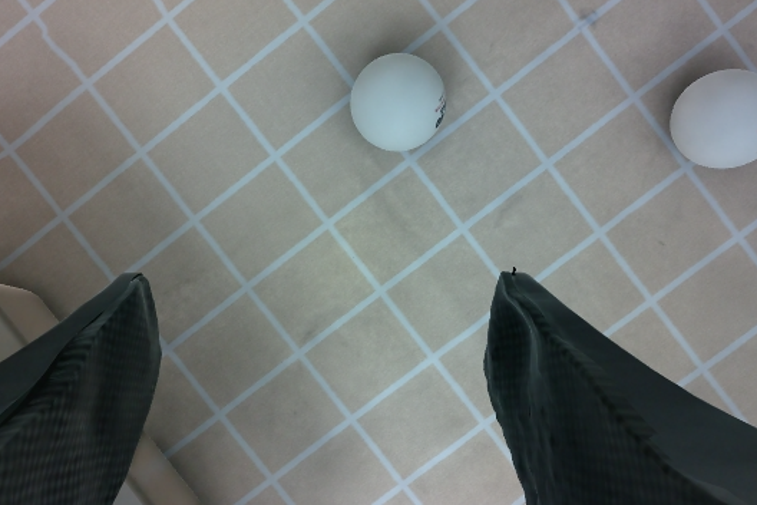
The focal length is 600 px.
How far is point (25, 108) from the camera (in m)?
0.280
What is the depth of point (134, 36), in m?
0.277
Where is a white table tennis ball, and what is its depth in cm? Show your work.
Position in the image: (384, 104)
Endpoints: (397, 53), (397, 150)
Apparent size = 150 - 53 = 97 px
Actual size ≈ 3.9 cm
Distance from the camera = focal length * actual size / apparent size = 600 * 3.9 / 97 = 24.1 cm
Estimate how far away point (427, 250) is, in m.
0.278
